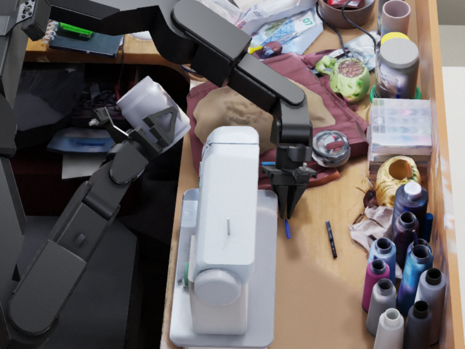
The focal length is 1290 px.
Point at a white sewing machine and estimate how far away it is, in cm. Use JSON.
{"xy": [212, 289], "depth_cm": 220.7}
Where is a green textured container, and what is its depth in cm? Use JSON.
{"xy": [344, 74], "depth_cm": 277.6}
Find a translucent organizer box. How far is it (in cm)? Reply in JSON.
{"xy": [390, 124], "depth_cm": 262.9}
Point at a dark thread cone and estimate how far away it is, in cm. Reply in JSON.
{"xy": [420, 310], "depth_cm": 230.9}
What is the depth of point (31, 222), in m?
3.253
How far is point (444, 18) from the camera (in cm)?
404.9
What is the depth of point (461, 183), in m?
2.606
